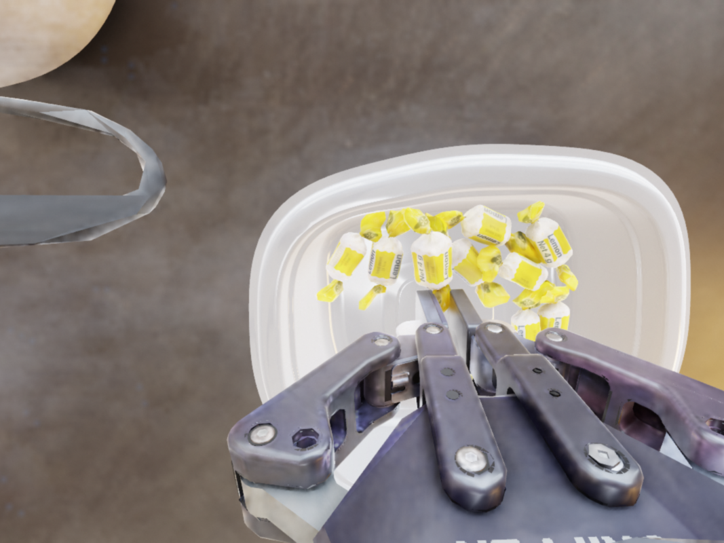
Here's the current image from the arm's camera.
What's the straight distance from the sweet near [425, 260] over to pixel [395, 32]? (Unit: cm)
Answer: 10.0 cm
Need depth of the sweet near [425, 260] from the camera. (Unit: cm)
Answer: 14.7 cm
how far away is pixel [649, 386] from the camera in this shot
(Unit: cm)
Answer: 9.2 cm
